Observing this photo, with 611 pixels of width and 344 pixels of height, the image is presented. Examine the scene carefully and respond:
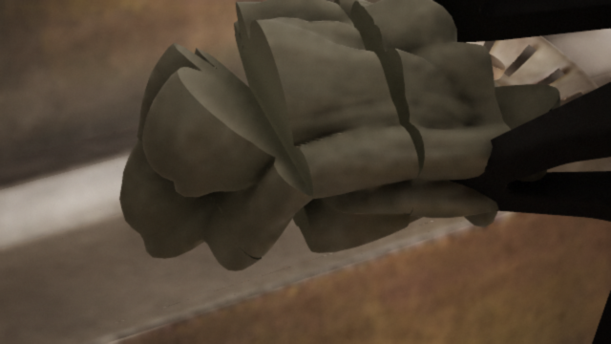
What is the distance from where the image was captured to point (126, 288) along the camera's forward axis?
16.70 inches

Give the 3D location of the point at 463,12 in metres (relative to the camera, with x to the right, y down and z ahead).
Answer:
(0.039, -0.040, 0.391)

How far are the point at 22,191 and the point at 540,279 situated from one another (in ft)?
0.51

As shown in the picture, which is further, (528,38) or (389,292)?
(528,38)

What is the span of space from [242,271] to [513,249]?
0.278 feet

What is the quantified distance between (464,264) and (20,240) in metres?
0.13

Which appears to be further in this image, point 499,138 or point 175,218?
point 175,218

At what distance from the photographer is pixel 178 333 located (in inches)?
16.25

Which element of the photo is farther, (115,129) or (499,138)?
(115,129)

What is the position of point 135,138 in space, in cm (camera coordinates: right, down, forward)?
(-5.2, -1.0, 47.8)

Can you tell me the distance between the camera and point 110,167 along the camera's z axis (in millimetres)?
465

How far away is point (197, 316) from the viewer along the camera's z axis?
41.4 cm

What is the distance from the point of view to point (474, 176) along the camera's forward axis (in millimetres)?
358

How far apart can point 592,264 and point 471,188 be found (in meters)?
0.13

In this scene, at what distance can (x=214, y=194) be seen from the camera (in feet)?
1.28

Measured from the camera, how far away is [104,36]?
0.47 metres

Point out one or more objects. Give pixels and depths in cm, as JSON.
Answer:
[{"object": "grey green cloth", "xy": [339, 126], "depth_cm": 35.5}]

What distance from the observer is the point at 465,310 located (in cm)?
46.2
